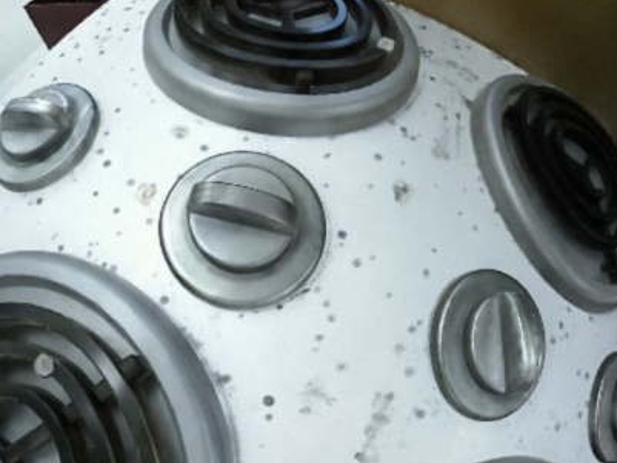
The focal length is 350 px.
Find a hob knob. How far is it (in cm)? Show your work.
Location: (237, 236)
Edge pixels: (186, 219), (298, 219)
Span in the image = 298 - 186 = 112 px
Actual span ~ 3.2 cm
Depth = focal length * actual span / span in the image = 350 * 3.2 / 112 = 10.0 cm
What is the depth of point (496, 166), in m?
0.118
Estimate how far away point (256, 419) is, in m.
0.093
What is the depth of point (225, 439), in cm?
8.6
